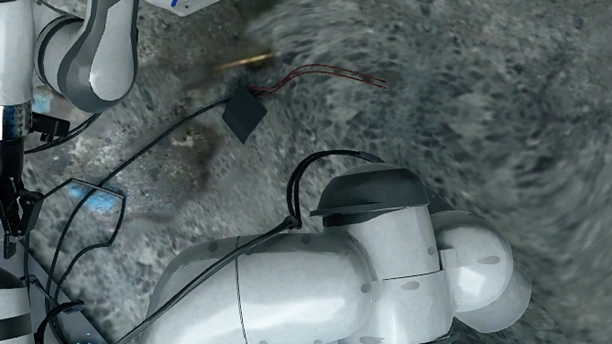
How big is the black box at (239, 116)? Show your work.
Actual size ≈ 7.1 cm
Opposite edges: (229, 127), (256, 99)
Size in pixels = sqrt((256 - 229)^2 + (127 - 99)^2) = 39 px
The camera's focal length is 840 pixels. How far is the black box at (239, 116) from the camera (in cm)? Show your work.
Distance = focal length * actual size / size in pixels = 840 * 7.1 / 39 = 152.9 cm
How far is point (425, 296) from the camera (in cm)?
78.1
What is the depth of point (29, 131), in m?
1.081
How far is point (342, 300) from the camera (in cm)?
71.0
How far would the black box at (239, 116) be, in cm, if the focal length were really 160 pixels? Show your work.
Distance = focal length * actual size / size in pixels = 160 * 7.1 / 39 = 29.1 cm
